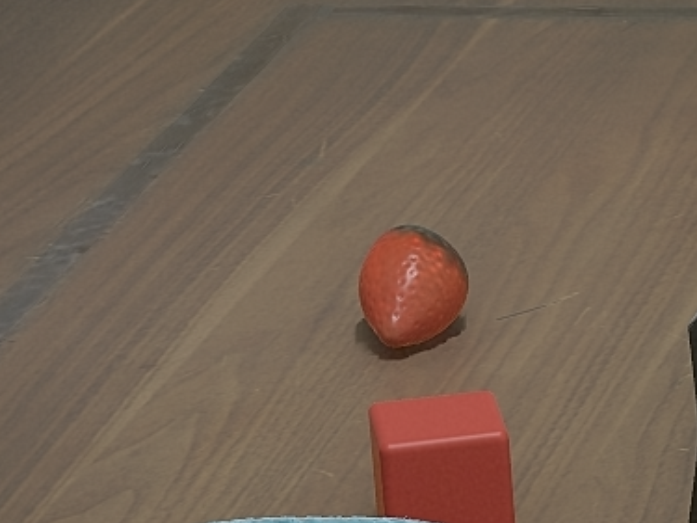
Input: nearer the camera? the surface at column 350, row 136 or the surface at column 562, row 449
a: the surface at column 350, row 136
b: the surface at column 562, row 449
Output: b
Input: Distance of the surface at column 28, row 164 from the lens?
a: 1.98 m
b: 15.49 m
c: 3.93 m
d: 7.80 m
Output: a
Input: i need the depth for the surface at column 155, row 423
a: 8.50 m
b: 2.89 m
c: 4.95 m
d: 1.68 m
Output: d
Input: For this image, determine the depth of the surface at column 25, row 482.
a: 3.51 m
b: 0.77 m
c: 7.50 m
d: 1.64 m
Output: d
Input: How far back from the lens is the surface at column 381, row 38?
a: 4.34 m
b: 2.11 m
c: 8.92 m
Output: b
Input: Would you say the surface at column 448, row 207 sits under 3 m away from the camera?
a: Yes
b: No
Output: a
